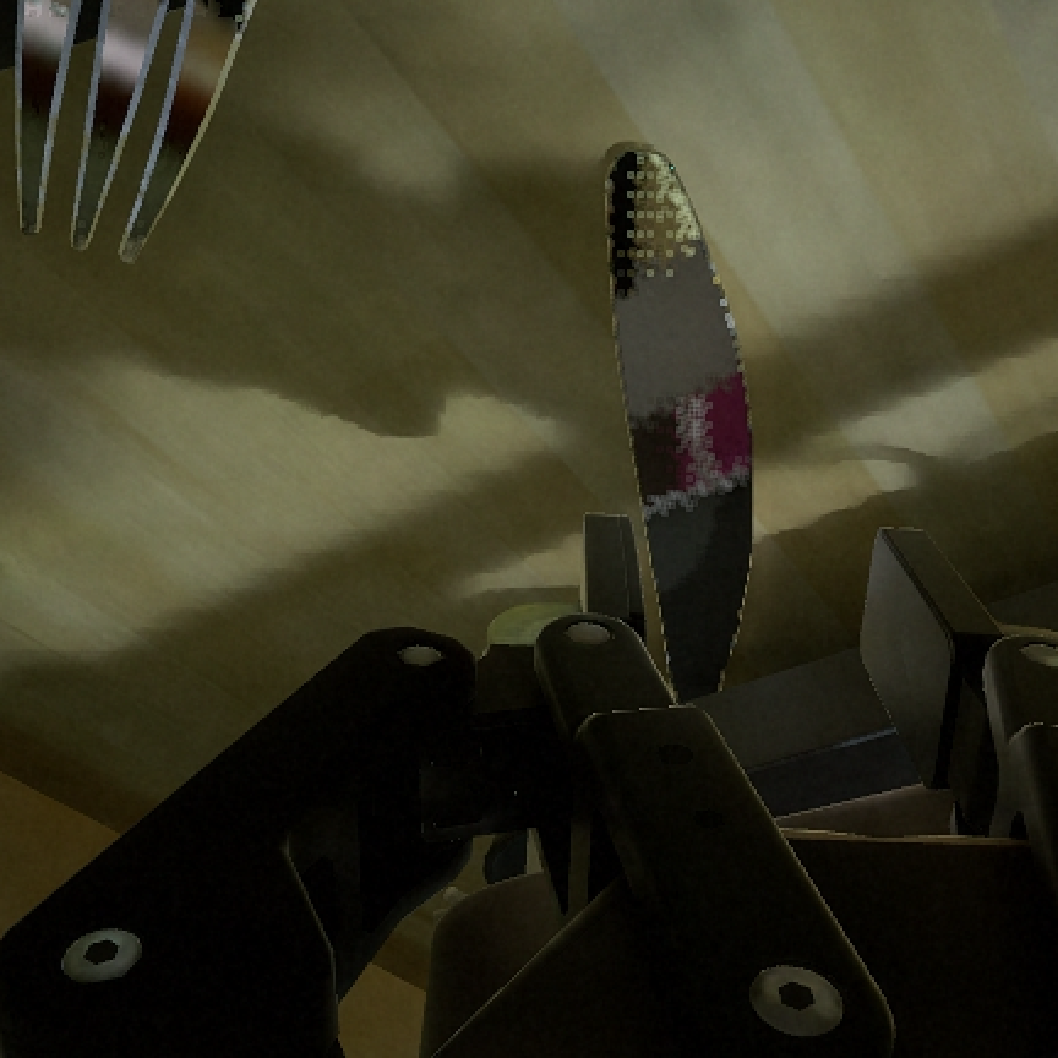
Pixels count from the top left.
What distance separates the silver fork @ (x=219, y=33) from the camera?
Looks like 4.1 inches.
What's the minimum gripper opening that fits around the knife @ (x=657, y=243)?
About 0.8 inches.
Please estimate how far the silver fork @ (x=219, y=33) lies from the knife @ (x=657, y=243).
They're about 3.3 inches apart.
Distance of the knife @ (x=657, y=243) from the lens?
It's about 6.8 inches away.
